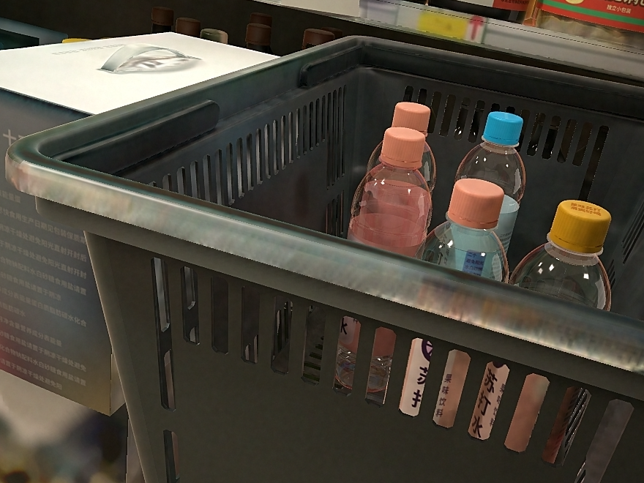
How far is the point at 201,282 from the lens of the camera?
0.886 ft

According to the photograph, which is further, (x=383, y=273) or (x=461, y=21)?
(x=461, y=21)

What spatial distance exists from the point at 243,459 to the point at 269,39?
2.165 ft

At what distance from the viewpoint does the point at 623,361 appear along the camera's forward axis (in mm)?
197

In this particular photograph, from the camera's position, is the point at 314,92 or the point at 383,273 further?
the point at 314,92

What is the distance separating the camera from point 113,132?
321 millimetres

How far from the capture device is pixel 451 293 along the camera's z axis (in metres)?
0.210

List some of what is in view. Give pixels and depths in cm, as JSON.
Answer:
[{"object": "shopping basket", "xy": [276, 471], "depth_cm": 31.2}]

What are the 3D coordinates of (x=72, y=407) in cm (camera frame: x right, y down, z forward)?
(-19.0, 12.7, 50.8)

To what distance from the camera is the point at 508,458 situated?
255 mm

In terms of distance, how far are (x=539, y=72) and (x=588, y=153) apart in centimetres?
8.6

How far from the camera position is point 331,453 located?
291mm

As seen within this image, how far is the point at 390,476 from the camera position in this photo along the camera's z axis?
0.934ft

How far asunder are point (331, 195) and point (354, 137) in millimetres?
74

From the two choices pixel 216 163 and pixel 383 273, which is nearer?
pixel 383 273

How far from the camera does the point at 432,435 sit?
264 millimetres

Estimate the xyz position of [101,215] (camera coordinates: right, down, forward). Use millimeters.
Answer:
(-86, -10, 261)

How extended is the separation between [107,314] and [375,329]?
132mm
